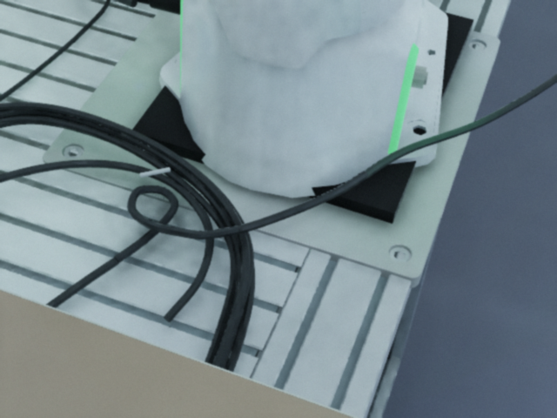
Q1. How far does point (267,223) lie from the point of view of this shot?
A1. Approximately 477 millimeters.

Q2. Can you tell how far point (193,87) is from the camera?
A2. It's roughly 540 millimeters from the lens.

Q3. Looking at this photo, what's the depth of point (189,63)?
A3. That's 538 millimeters.

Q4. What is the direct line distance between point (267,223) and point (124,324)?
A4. They're about 92 millimeters apart.

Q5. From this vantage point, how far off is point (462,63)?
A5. Somewhere near 630 millimeters.

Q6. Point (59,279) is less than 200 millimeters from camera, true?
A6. No

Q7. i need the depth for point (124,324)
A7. Its depth is about 472 millimeters.

